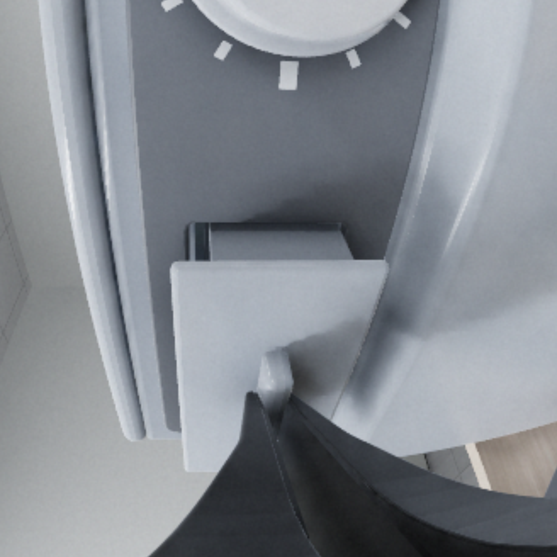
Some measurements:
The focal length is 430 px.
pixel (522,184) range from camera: 9.6 centimetres
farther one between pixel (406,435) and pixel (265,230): pixel (406,435)
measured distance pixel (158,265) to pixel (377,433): 11.2 centimetres
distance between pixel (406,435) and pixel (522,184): 11.7 centimetres
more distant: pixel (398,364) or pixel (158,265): pixel (398,364)
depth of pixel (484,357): 14.2 centimetres
